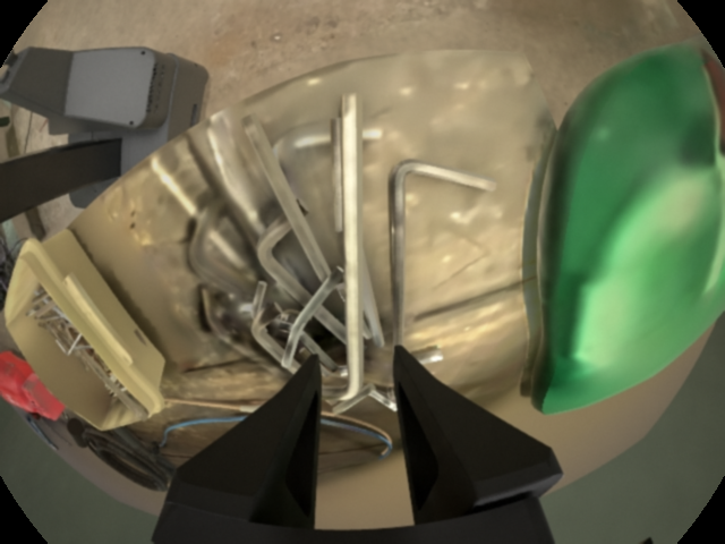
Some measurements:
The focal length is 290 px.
Operator: Camera-to-hex key at (356, 321) range, in cm?
Robot: 14.5 cm
Operator: I want to know how far the spot at (256, 313) is from the spot at (424, 494). [cm]
Robot: 13.2 cm
Operator: Now find how far the spot at (344, 158) is from the hex key at (356, 321). [cm]
Robot: 8.0 cm
Operator: Camera-to-spot at (256, 313) range, in cm?
Robot: 16.2 cm
Operator: Not the pixel distance, the real one: how far is the spot at (380, 458) from the spot at (295, 466), in cm?
Robot: 21.5 cm
